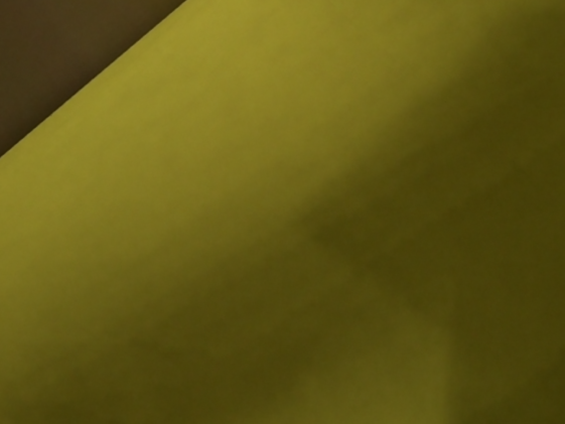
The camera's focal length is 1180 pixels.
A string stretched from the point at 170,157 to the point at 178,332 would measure 17 mm.
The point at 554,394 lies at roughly 106 mm from the camera.
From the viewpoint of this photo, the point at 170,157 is 113 mm away.
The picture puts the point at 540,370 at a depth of 107 mm.
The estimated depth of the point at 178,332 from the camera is 107 mm.
